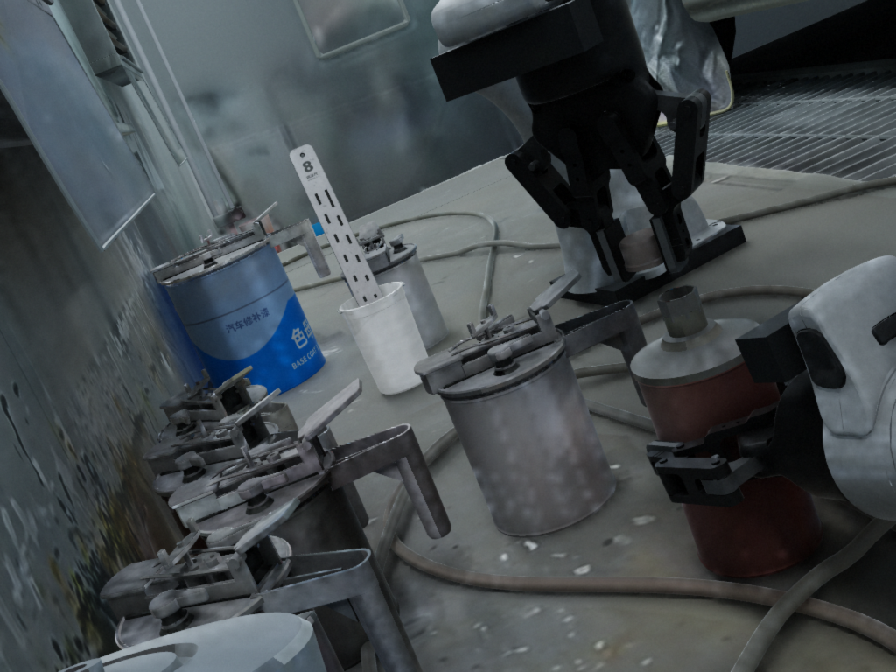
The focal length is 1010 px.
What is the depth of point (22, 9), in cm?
98.5
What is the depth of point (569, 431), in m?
0.789
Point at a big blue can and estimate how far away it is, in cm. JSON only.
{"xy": [210, 292], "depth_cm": 143.6}
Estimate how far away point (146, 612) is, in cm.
61.7
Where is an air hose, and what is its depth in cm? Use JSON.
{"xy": [703, 588], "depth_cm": 64.6}
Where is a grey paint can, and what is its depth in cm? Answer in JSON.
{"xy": [493, 407], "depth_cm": 77.2}
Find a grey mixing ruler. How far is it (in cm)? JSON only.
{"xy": [323, 193], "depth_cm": 134.1}
